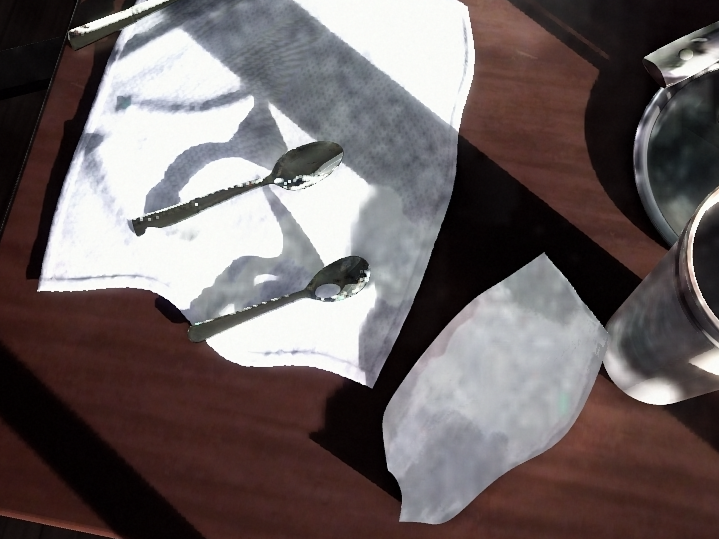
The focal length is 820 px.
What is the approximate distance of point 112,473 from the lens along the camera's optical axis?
0.546m

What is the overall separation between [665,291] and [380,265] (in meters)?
0.219

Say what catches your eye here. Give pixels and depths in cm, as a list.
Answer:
- saucepan (659,66): 50.4 cm
- small white napkin (476,376): 55.0 cm
- spoon (322,154): 59.7 cm
- silver utensil (96,28): 64.2 cm

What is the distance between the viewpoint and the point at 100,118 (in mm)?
622

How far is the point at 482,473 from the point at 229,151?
0.959 feet

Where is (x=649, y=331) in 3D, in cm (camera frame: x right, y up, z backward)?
(15.8, -3.4, -44.7)

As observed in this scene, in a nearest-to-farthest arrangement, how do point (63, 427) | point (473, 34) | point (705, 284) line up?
point (705, 284) → point (63, 427) → point (473, 34)

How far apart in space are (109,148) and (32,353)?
6.24 inches

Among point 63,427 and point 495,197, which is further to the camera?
point 495,197

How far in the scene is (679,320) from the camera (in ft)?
1.315

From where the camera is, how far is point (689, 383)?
0.456 metres

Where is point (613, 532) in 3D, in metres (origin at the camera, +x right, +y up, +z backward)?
(0.163, -0.168, -0.526)

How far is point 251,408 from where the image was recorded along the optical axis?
0.556 m

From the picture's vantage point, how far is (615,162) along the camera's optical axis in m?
0.601

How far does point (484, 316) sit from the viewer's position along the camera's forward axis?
56.7 cm

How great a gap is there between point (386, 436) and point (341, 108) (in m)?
0.245

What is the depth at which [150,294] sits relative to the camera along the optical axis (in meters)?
0.582

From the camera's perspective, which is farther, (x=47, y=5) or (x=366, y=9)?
(x=47, y=5)
